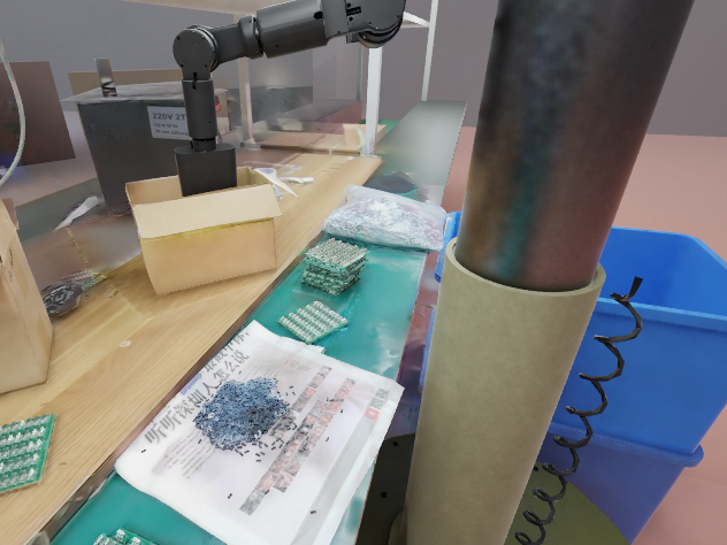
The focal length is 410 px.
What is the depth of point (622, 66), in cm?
29.6
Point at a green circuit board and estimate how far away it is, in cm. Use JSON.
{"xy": [8, 454], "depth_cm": 42.3}
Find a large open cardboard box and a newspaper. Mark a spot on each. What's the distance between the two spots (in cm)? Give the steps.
Large open cardboard box: at (199, 240), depth ≈ 69.7 cm
Newspaper: at (266, 534), depth ≈ 37.6 cm
Gap in the image plane ≈ 32.7 cm
Depth gap = 69.7 - 37.6 = 32.1 cm
Distance = sqrt(gap in the image plane^2 + depth gap^2) = sqrt(32.7^2 + 32.1^2) = 45.8 cm
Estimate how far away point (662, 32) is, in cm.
28.9
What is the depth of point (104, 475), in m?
0.419
